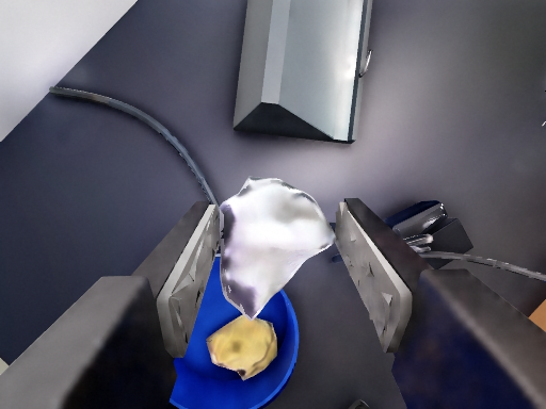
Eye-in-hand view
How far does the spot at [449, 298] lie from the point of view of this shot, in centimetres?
Roughly 3.1 centimetres.
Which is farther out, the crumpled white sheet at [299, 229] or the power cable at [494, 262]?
The power cable.
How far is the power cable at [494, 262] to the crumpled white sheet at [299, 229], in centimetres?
Roughly 10.1 centimetres.
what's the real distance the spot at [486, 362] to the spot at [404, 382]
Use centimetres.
Roughly 2.2 centimetres.
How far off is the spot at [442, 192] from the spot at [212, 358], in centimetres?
Roughly 18.4 centimetres.
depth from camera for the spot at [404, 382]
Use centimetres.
Roughly 4.2 centimetres.
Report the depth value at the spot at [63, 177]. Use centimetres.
Roughly 15.9 centimetres.
